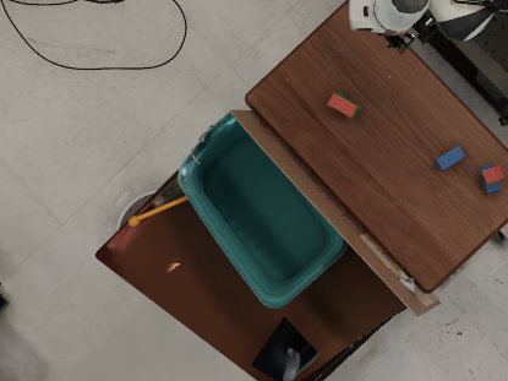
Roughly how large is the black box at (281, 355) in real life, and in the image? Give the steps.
Real size ≈ 11.7 cm
Endpoints: (264, 373), (302, 335)
Size in the image = sqrt((302 - 264)^2 + (373 - 335)^2) = 54 px
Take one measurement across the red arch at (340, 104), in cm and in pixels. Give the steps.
Real size ≈ 6.1 cm
Endpoints: (330, 99), (354, 112)
Size in the image = sqrt((354 - 330)^2 + (112 - 99)^2) = 27 px
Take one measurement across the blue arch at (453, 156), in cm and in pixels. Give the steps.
Real size ≈ 6.1 cm
Endpoints: (438, 166), (462, 151)
Size in the image = sqrt((462 - 438)^2 + (166 - 151)^2) = 28 px
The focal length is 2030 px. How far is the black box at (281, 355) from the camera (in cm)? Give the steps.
Distance from the camera = focal length * real size / size in the image = 2030 * 11.7 / 54 = 439.8 cm
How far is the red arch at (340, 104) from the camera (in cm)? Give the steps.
Distance from the camera = focal length * real size / size in the image = 2030 * 6.1 / 27 = 458.6 cm
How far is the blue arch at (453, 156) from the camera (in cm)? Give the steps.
Distance from the camera = focal length * real size / size in the image = 2030 * 6.1 / 28 = 442.2 cm
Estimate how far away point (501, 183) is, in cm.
445.8
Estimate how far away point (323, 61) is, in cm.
451.2
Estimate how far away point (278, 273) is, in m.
4.62
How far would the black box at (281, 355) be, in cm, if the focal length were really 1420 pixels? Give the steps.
Distance from the camera = focal length * real size / size in the image = 1420 * 11.7 / 54 = 307.7 cm
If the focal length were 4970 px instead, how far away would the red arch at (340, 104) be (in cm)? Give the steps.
Distance from the camera = focal length * real size / size in the image = 4970 * 6.1 / 27 = 1122.9 cm
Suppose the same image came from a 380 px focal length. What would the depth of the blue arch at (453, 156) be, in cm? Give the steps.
Distance from the camera = focal length * real size / size in the image = 380 * 6.1 / 28 = 82.8 cm
